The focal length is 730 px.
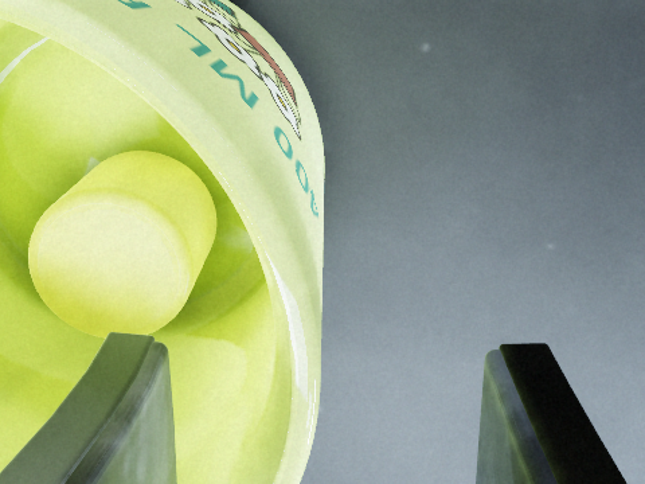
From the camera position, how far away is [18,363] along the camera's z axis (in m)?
0.146

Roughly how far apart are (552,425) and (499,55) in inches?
4.32

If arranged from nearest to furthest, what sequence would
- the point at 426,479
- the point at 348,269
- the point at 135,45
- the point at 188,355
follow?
1. the point at 135,45
2. the point at 188,355
3. the point at 348,269
4. the point at 426,479

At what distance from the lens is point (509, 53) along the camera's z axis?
0.158 m

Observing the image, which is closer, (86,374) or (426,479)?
(86,374)

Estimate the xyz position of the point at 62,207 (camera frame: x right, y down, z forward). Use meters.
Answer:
(-0.046, -0.006, 0.131)

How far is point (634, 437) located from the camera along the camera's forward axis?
0.190m

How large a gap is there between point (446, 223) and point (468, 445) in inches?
2.46

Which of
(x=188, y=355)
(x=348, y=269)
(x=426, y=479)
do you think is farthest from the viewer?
(x=426, y=479)

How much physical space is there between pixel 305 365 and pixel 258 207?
1.8cm

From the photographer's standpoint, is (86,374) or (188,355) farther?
(188,355)

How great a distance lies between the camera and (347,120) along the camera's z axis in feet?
0.537

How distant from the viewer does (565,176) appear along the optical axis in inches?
6.58

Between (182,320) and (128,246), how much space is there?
0.128 feet

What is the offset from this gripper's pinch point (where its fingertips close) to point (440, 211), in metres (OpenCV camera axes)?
(0.027, -0.028, 0.082)

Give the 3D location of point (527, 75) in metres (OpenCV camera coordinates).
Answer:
(0.045, -0.037, 0.160)

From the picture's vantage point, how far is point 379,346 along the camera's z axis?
0.183m

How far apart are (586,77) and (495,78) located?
0.020 m

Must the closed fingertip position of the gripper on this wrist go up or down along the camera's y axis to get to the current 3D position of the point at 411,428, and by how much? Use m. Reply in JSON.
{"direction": "down", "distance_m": 0.028}

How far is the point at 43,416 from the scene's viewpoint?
135 millimetres

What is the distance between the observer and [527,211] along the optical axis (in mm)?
170

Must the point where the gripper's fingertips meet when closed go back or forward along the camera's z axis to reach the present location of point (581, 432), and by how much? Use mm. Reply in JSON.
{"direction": "back", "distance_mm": 23}

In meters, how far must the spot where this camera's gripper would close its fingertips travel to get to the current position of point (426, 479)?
0.119

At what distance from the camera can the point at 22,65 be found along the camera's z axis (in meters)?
0.152

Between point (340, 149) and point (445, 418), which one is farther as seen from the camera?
point (445, 418)

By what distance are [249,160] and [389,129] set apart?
0.098 metres

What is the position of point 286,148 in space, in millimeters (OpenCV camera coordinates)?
(-5, -12, 95)
